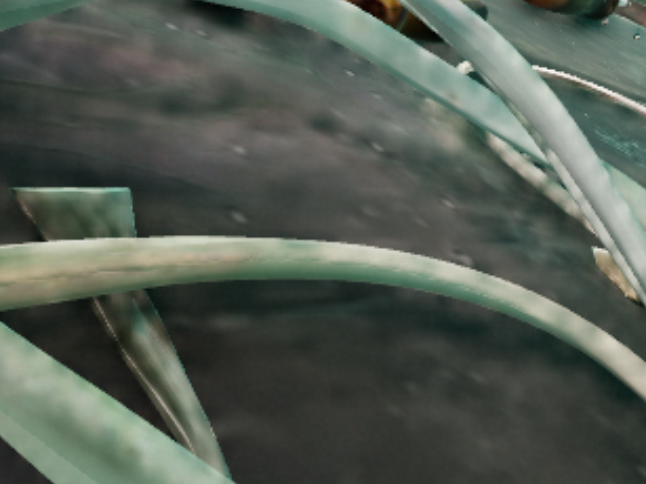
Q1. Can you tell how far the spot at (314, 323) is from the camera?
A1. 4.6 in

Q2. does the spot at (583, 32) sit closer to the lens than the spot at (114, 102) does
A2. No

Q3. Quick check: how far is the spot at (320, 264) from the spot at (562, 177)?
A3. 2.7 in

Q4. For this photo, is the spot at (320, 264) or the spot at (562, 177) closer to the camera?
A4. The spot at (320, 264)

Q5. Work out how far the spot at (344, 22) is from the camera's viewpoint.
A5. 6.9 in

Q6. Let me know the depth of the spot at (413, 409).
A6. 4.4 in

